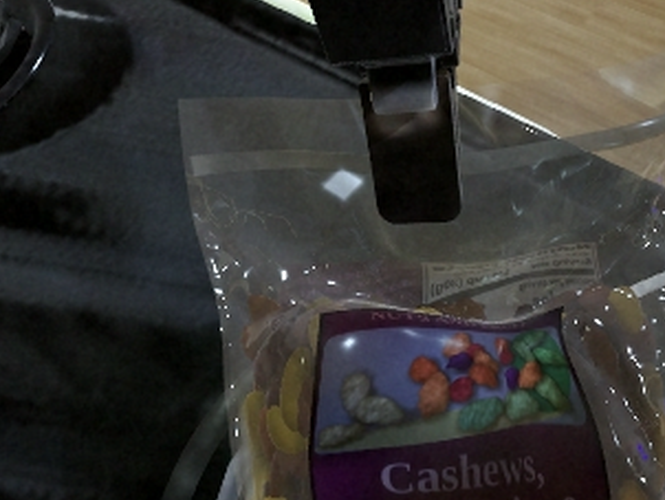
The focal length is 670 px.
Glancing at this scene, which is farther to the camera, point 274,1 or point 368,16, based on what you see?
point 274,1

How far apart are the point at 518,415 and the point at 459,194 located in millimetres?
56

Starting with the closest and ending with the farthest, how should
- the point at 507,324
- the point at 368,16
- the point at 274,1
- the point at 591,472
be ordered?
the point at 368,16 → the point at 591,472 → the point at 507,324 → the point at 274,1

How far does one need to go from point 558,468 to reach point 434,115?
0.291 ft

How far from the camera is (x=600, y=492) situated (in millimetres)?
154

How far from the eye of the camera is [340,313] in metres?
0.183

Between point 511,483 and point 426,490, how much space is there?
0.020m

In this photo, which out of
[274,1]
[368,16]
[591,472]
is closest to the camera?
[368,16]

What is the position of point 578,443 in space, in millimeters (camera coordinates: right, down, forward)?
(59, 46, 157)

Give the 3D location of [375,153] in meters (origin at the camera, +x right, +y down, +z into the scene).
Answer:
(0.011, -0.024, 0.167)

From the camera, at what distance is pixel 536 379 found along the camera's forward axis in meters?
0.165

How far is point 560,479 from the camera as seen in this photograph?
0.155 metres

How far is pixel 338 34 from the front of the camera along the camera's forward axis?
0.129 metres

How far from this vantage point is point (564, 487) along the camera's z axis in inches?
6.07

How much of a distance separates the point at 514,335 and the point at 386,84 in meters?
0.075

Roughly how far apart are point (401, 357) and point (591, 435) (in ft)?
0.161

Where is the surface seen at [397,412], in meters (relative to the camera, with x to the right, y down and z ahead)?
(0.016, 0.039, 0.162)

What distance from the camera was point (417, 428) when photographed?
0.159 meters

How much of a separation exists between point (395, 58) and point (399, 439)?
8.7cm

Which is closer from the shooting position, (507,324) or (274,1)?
(507,324)

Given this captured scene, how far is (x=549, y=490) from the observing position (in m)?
0.154

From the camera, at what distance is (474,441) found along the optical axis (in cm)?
15.8

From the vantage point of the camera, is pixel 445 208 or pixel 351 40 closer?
pixel 351 40
